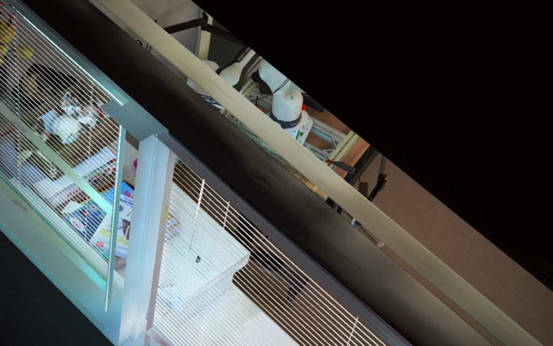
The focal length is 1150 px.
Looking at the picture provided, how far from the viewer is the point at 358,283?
7.668 ft

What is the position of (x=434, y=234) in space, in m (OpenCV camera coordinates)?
(0.725, 0.281, 5.273)

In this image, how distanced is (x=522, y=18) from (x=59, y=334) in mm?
2207

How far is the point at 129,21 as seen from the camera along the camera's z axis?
2666 millimetres

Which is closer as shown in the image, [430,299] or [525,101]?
[525,101]

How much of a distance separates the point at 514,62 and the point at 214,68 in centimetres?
166.6

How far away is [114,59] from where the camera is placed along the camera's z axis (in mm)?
2645

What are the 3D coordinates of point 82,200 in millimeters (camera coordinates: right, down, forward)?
(-613, 88, 3641)

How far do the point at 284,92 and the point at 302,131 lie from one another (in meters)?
0.288

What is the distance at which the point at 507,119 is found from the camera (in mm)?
2067

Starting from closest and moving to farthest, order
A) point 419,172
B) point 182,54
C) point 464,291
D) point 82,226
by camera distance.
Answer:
point 419,172
point 464,291
point 182,54
point 82,226

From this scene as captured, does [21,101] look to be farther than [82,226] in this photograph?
Yes

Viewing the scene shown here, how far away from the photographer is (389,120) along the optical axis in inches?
79.48

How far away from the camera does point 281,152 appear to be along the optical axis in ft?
8.112

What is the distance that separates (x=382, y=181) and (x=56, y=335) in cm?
126.6

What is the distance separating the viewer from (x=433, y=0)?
225.4 cm

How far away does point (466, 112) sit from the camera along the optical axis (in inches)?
81.21

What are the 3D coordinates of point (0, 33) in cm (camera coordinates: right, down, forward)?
(-83.6, -42.3, 348.5)

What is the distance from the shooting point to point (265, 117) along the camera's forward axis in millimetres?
2534

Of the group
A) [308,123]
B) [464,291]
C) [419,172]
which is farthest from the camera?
[308,123]

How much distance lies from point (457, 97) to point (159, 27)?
0.860 metres

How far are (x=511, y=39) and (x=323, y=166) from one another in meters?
0.496

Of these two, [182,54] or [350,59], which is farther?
[182,54]
